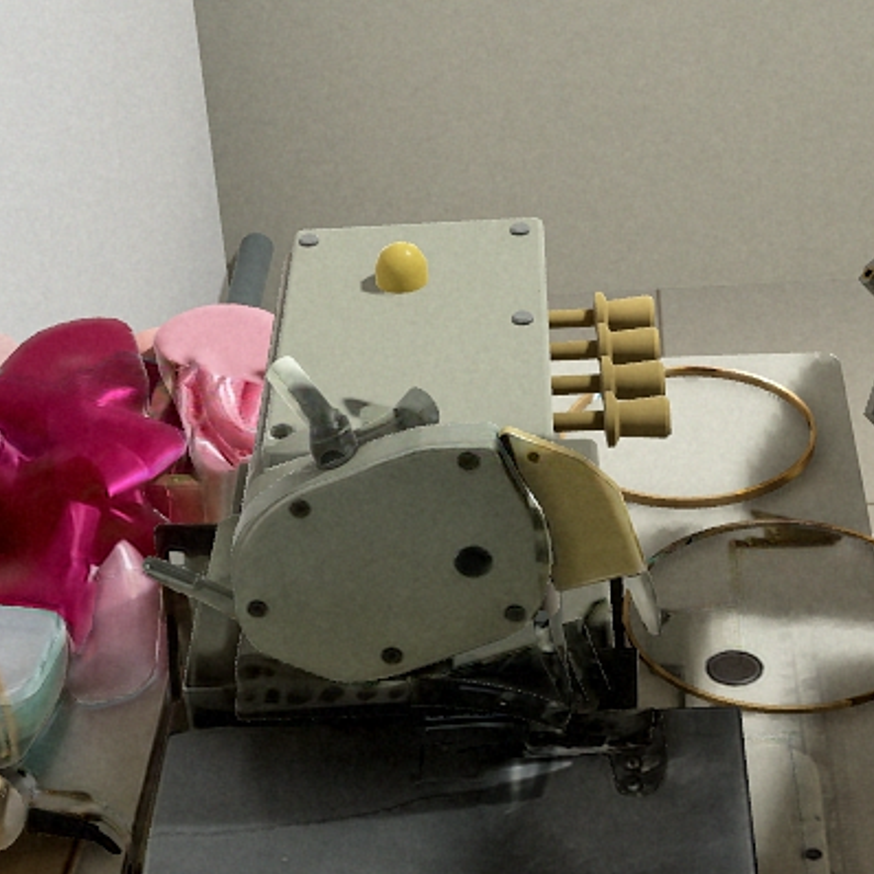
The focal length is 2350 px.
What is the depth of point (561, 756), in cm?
88.1
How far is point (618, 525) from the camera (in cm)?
83.0
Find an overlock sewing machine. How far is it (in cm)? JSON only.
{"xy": [273, 613], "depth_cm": 84.4}
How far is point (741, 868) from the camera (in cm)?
82.1
